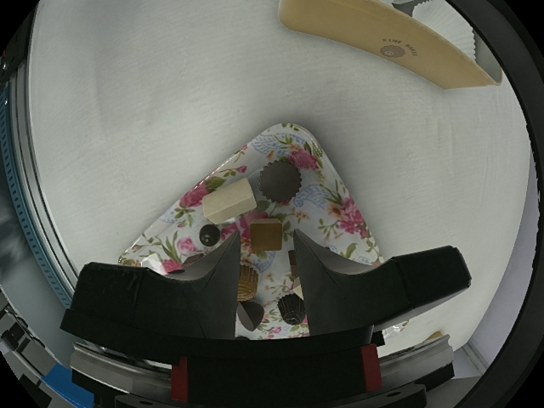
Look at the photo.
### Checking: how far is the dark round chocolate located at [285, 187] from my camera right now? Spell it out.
one hundred forty millimetres

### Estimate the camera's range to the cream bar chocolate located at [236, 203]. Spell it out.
one hundred thirty-three millimetres

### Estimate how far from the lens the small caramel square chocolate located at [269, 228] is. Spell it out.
one hundred forty-six millimetres

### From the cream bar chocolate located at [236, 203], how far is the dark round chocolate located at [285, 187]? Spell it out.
thirty-four millimetres

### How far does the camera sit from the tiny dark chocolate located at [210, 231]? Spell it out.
one hundred fifty-three millimetres

